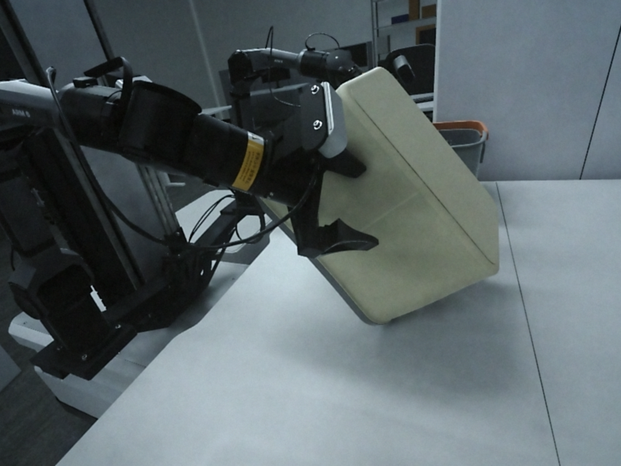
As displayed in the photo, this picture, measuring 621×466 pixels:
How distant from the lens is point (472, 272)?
0.429m

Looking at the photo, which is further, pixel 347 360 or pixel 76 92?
pixel 347 360

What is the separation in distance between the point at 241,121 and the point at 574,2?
2.835 feet

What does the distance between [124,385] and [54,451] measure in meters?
0.688

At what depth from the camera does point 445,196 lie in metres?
0.431

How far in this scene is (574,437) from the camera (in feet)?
1.274

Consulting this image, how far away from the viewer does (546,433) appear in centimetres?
39.5

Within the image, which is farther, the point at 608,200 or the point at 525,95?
the point at 525,95

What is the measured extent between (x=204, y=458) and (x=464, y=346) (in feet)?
1.335

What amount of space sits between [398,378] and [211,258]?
2.213ft

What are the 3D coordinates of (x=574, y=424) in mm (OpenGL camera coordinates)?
(312, -227, -400)

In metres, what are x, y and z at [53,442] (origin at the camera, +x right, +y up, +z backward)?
(-1.037, -0.842, -1.268)

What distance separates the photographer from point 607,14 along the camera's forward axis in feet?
2.608

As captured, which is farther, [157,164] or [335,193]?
[335,193]

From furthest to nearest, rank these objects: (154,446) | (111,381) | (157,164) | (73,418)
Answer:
(73,418) → (111,381) → (154,446) → (157,164)

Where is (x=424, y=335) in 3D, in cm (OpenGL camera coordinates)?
(18.7, -16.9, -54.7)

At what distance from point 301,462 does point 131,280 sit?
63.5cm

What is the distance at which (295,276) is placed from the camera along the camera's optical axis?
0.746m

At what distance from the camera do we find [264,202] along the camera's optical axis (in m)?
0.498

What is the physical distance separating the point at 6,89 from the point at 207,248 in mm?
269

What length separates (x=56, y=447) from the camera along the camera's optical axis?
1248 millimetres

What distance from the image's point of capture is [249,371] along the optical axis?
1.738 feet

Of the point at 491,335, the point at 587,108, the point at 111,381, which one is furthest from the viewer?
the point at 111,381
